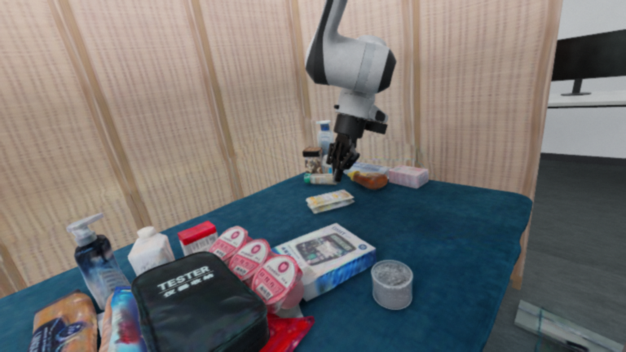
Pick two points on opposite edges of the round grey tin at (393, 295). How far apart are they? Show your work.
True size ≈ 5.6 cm
Opposite edges: (372, 294), (412, 297)
Size in the image = sqrt((412 - 372)^2 + (297 - 294)^2) = 40 px
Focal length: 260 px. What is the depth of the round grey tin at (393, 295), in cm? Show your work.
Depth = focal length * true size / size in the image = 260 * 5.6 / 40 = 36.4 cm
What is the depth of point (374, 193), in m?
0.755
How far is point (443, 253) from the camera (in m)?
0.472
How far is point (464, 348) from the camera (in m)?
0.307
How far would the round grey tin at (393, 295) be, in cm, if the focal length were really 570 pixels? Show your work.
Depth = focal length * true size / size in the image = 570 * 5.6 / 40 = 79.8 cm
